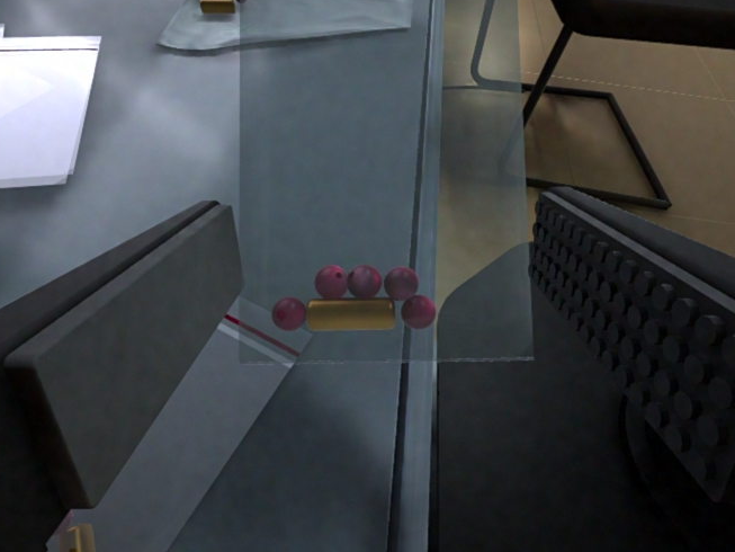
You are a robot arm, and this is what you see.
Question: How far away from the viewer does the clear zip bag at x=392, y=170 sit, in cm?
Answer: 9.2 cm

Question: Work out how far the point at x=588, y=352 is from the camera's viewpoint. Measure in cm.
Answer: 44.6 cm

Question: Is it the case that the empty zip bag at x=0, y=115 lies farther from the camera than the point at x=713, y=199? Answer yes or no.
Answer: No

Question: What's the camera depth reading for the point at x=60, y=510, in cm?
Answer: 4.8 cm

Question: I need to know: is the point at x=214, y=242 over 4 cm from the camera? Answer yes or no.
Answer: Yes

